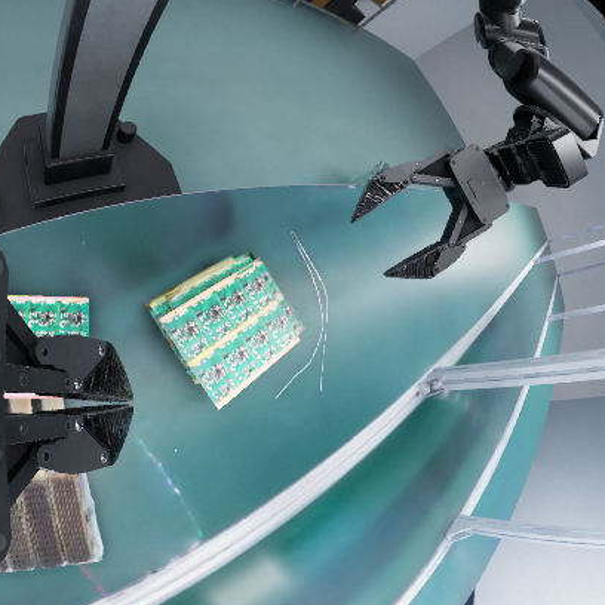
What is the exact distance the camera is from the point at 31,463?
7.4 cm

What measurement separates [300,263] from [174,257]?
18.4 cm

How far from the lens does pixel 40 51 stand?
0.926m

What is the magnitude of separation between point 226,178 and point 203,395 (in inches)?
48.90

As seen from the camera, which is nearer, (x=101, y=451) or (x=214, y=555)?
(x=101, y=451)

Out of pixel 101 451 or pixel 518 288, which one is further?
pixel 518 288

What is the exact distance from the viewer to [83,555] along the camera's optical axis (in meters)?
0.192

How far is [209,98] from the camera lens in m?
1.457

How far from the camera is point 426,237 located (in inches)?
30.55

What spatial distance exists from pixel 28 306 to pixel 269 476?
32.3 cm

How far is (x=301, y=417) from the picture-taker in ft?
1.360

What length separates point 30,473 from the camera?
0.073 meters

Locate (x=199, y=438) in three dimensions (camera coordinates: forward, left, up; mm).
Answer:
(322, 106, -142)

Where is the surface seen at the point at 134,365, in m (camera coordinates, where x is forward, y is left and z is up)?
(0.298, 0.164, -0.059)

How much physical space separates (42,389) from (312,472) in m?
0.381

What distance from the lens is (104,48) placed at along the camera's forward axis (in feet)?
1.267

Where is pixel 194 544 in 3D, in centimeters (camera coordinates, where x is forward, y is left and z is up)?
(28.2, 10.8, -25.9)

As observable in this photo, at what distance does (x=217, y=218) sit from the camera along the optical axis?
0.406 metres

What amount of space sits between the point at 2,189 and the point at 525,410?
1912 mm

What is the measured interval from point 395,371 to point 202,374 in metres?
0.382

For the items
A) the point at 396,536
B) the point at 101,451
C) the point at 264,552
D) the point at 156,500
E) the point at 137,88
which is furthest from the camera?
the point at 137,88

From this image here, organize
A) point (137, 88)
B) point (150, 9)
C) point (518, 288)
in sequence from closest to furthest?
point (150, 9), point (137, 88), point (518, 288)

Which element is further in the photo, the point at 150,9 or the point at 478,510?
the point at 478,510
